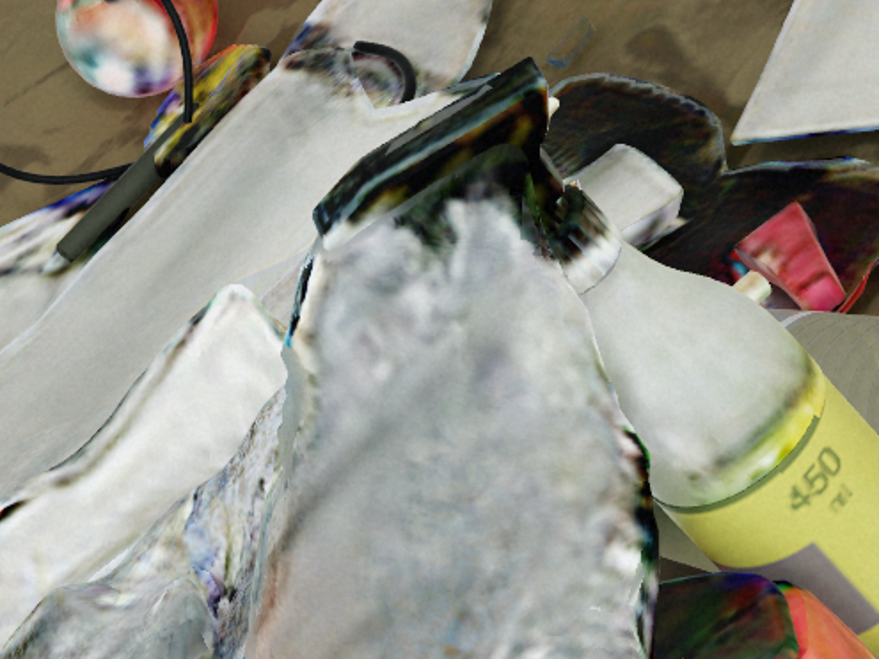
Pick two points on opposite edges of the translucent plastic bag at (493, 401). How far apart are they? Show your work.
True span ≈ 9.7 cm
Endpoints: (284, 401), (617, 401)
Span in pixels = 617 - 284 = 333 px
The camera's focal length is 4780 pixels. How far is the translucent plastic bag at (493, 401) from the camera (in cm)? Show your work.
Depth = focal length * true span / span in pixels = 4780 * 9.7 / 333 = 139.2 cm
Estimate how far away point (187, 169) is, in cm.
197.0
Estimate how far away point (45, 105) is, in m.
2.161
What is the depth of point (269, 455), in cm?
149.7
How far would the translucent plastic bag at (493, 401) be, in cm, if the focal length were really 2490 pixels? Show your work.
Depth = focal length * true span / span in pixels = 2490 * 9.7 / 333 = 72.5 cm
